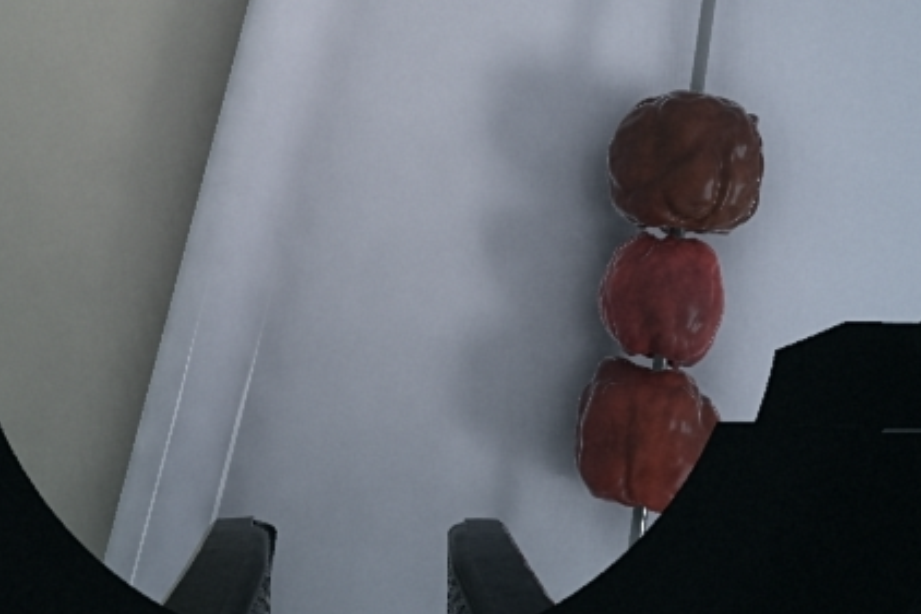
Would moving the gripper 10 cm in its pointing direction leave it still before the dark red date located at (684, 151)? Reply YES or NO. NO
Still short of the point at (319, 339) after the jaws advance 16 cm straight ahead? Reply YES or NO. NO
sideways + vertical offset from gripper axis to the dark red date located at (684, 151)
Report lengths in cm. Round it. Right: 6 cm; up: 4 cm
